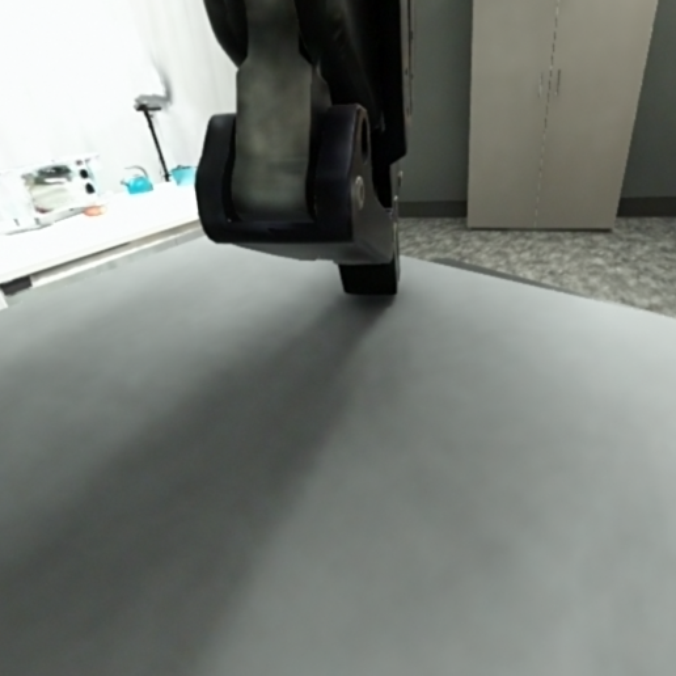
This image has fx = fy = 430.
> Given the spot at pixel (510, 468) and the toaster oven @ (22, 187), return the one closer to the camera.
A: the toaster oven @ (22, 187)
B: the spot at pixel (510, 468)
B: the spot at pixel (510, 468)
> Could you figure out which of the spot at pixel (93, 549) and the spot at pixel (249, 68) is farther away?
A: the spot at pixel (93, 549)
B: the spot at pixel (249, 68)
A: the spot at pixel (93, 549)
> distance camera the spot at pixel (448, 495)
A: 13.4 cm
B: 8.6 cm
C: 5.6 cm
B: 8.6 cm
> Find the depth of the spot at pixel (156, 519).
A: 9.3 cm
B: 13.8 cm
A: 9.3 cm
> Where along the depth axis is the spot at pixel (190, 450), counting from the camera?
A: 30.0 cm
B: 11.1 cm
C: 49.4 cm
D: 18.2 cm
B: 11.1 cm
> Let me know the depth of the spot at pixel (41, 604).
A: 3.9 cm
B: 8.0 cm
B: 8.0 cm
